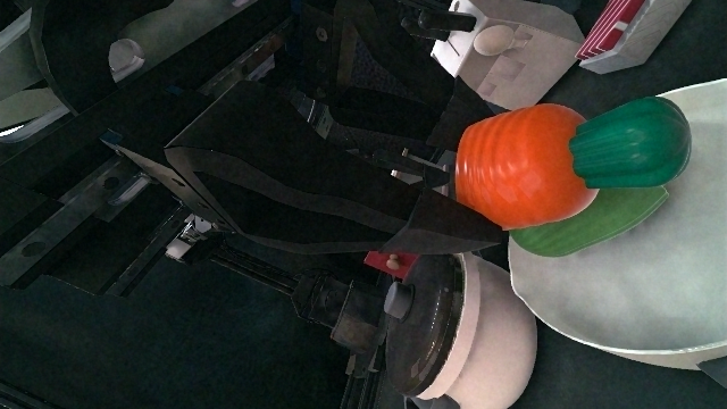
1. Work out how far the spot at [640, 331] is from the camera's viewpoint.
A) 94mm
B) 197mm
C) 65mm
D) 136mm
A
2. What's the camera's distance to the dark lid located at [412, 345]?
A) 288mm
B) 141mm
B
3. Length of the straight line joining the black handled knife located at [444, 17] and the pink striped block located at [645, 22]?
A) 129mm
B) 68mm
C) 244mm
A
